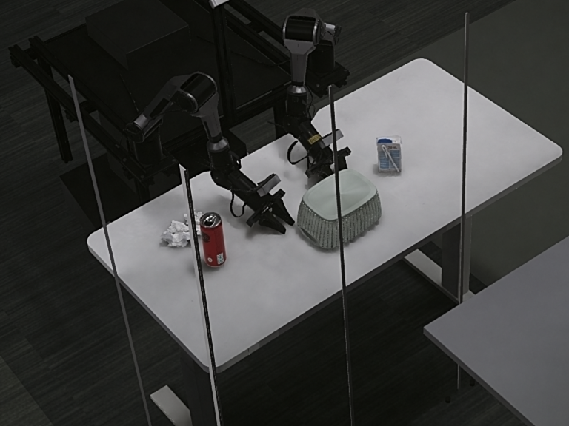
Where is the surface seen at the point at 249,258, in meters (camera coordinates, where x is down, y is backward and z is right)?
(0.118, -3.306, -0.091)

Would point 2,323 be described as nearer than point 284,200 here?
No

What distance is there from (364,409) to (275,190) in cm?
79.7

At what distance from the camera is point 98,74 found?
394.0 centimetres

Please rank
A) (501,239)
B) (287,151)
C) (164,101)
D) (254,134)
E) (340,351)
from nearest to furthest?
1. (164,101)
2. (287,151)
3. (340,351)
4. (501,239)
5. (254,134)

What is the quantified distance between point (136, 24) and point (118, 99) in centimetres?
29.7

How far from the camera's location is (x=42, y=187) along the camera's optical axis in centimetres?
469.8

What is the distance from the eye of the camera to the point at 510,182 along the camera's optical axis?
3449 mm

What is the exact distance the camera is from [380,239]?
3.325m

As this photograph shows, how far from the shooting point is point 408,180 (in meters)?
3.484

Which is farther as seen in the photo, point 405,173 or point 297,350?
point 297,350

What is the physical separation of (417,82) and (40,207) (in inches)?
61.64

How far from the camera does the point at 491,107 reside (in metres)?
3.686

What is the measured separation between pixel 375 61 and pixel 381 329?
1.431 meters

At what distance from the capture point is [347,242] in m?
3.325

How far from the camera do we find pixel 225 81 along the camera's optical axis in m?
3.622

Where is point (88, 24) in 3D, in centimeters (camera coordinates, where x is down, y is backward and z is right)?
(-59.9, -404.9, -62.2)
